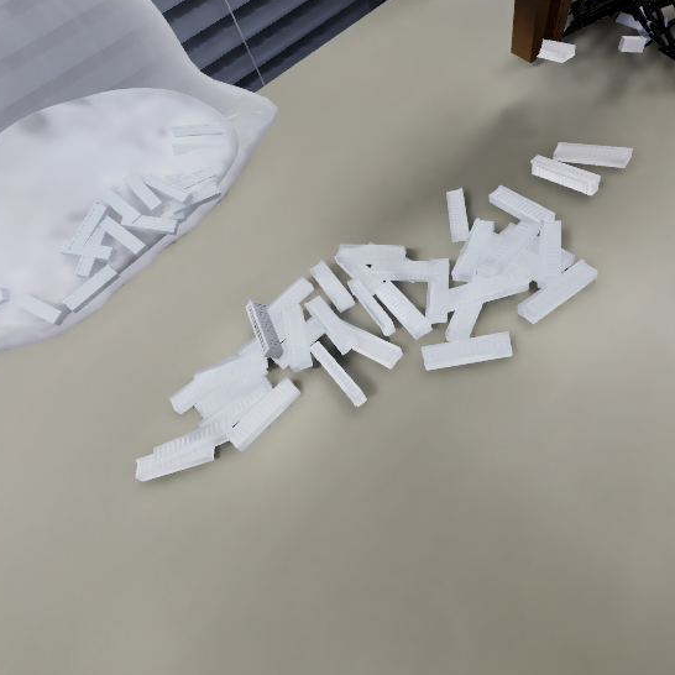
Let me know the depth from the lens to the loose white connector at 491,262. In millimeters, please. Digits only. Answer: 164
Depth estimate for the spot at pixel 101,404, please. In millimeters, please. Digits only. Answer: 205
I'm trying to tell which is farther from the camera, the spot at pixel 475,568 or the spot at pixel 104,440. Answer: spot at pixel 104,440
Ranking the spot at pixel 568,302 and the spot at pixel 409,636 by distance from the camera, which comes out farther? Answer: spot at pixel 568,302
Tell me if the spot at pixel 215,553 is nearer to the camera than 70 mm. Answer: no
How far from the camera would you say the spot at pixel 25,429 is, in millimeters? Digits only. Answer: 213
